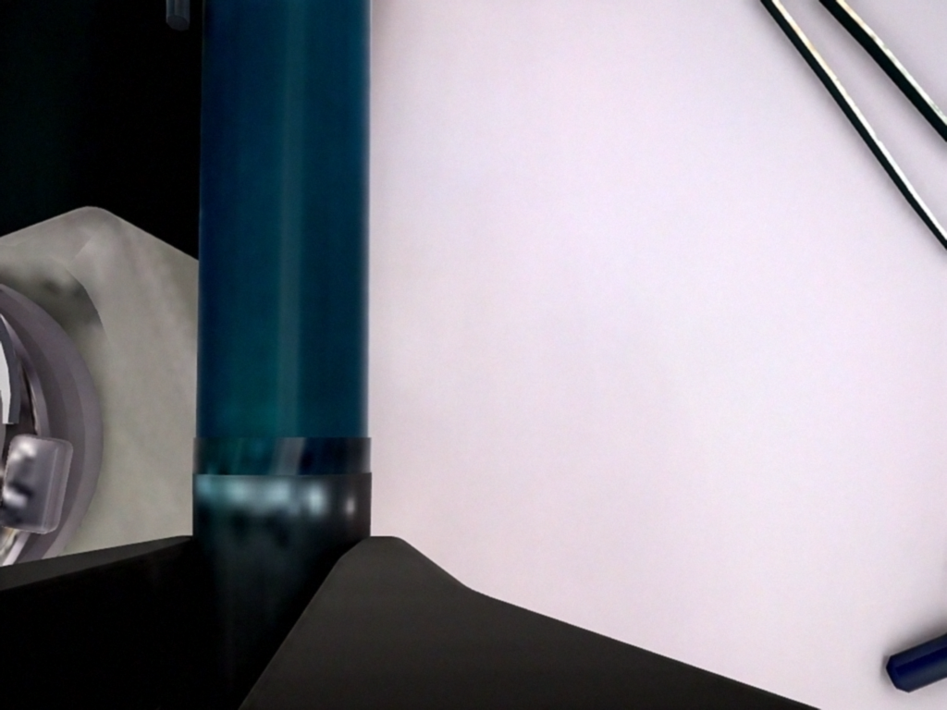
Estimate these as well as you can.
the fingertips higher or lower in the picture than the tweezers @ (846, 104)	Lower
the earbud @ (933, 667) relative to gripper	Right: 3.5 in, down: 2.2 in, forward: 3.3 in
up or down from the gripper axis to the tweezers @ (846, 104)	Up
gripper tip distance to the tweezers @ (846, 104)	5.7 in
